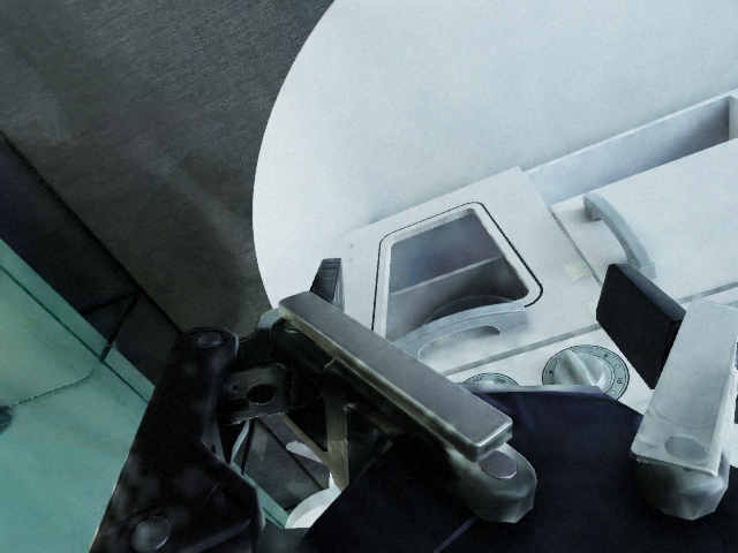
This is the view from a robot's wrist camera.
To aim the arm at the point at (507, 328), jog it 8 centimetres right and 16 centimetres down.
Per the wrist feed, pointing the jaws at the point at (497, 312) needs a move down.
From the fingertips, the distance to the point at (731, 186) comes to 41 centimetres.
To reach the point at (497, 312), the hand has to go right.
Looking down the gripper's axis, the fingertips are behind the point at (507, 328) by 19 centimetres.
In the pointing direction, the distance still to close between the jaws and the point at (497, 312) is 19 centimetres.
